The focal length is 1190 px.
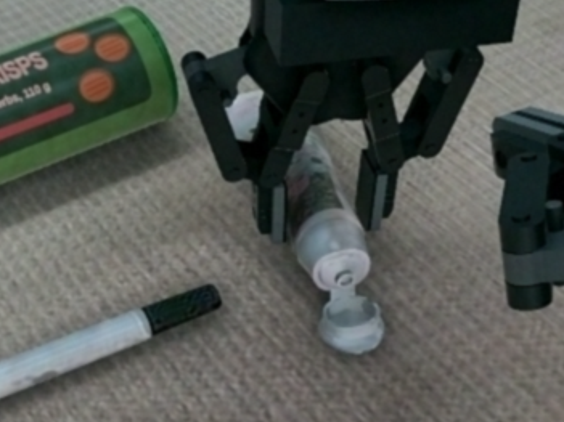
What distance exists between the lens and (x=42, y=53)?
1.999ft

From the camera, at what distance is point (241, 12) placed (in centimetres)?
75.9

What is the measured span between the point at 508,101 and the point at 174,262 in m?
0.229

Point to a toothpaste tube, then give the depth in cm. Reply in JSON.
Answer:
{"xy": [326, 207], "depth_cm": 56.3}

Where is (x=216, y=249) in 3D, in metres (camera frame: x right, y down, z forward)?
(-0.033, 0.020, 0.601)

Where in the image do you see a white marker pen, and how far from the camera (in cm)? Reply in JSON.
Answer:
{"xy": [79, 344], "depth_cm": 53.3}

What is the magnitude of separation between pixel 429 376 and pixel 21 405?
0.185 meters

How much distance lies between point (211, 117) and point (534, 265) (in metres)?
0.236

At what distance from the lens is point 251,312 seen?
1.870 feet

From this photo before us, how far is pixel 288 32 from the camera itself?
0.424 m

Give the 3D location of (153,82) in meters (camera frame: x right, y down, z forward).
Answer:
(-0.068, -0.068, 0.627)

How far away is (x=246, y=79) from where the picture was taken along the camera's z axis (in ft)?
2.318

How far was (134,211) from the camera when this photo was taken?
62.1 cm

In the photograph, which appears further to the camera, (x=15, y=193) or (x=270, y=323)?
(x=15, y=193)

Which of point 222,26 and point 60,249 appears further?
point 222,26

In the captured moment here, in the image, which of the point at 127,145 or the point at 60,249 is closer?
the point at 60,249

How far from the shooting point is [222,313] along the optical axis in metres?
0.569

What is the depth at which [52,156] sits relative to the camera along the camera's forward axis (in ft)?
2.023

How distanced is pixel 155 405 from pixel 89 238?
0.115m
